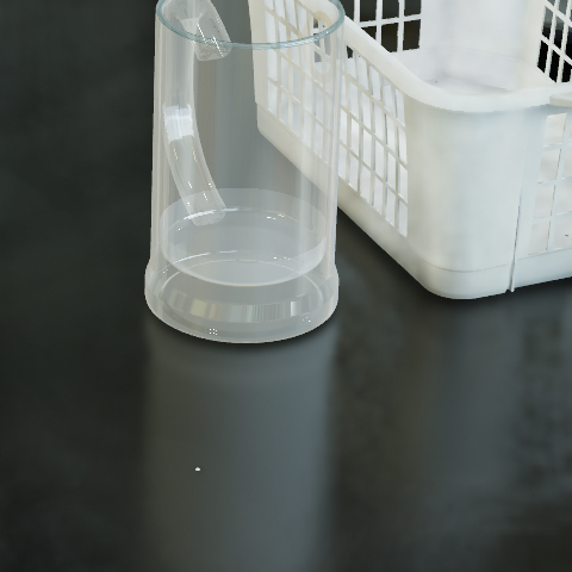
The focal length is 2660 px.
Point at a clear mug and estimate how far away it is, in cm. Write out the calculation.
Location: (216, 265)
Endpoints: (152, 168), (338, 172)
Apparent size = √((338 − 152)² + (172 − 168)²) = 186 px
True size ≈ 8.6 cm
Depth = focal length × true size / apparent size = 2660 × 8.6 / 186 = 123.0 cm
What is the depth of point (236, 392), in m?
1.208
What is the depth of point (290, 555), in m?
1.091
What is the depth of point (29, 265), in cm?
131.5
